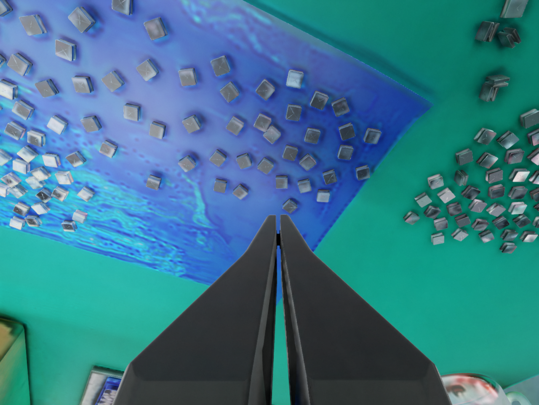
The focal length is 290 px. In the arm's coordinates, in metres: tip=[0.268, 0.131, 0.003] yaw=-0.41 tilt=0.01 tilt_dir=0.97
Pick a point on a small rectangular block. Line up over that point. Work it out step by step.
Small rectangular block: pixel (82, 17)
Where the gripper would land: (277, 185)
Offset right in the picture ≈ -0.065 m
Offset up in the picture ≈ 0.071 m
Picture right, in the arm's axes = (cos(yaw), sin(yaw)) = (cos(-0.41), sin(-0.41)) = (0.917, -0.399)
Picture up, in the arm's axes = (-sin(yaw), cos(yaw)) = (0.399, 0.917)
Move = offset right · picture right + offset up · picture up = -0.065 · (0.917, -0.399) + 0.071 · (0.399, 0.917) = (-0.031, 0.091) m
Target = tip + move = (0.268, 0.131) + (-0.031, 0.091) = (0.237, 0.222) m
Length of the move = √((-0.031)² + 0.091²) = 0.096 m
Already lined up (within 0.02 m)? 0.096 ≥ 0.02, so no
